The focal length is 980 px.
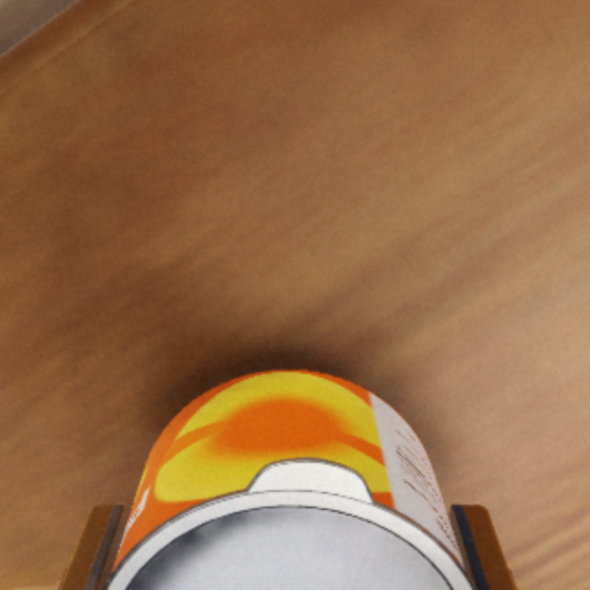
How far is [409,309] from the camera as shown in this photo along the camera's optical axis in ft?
0.696

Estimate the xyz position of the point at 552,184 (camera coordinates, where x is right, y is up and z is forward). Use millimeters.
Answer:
(53, 23, 205)

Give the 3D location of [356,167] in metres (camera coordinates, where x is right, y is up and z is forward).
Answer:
(0.013, 0.026, 0.204)

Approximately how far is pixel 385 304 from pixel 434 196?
0.025 meters

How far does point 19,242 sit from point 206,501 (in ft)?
0.289

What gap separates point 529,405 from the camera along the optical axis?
21.8 centimetres

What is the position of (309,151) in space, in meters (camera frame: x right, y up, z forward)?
(0.003, 0.029, 0.204)

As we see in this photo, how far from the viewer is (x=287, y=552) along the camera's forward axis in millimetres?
156

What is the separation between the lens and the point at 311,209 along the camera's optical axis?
20.7 cm

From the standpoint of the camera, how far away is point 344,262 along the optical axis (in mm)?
210

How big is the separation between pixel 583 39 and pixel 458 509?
96mm

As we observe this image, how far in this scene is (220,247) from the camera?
209 millimetres

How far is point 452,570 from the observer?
149 millimetres

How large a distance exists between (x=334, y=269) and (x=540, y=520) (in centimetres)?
7.7

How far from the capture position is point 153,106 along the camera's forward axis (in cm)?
20.1

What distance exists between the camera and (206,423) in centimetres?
18.1
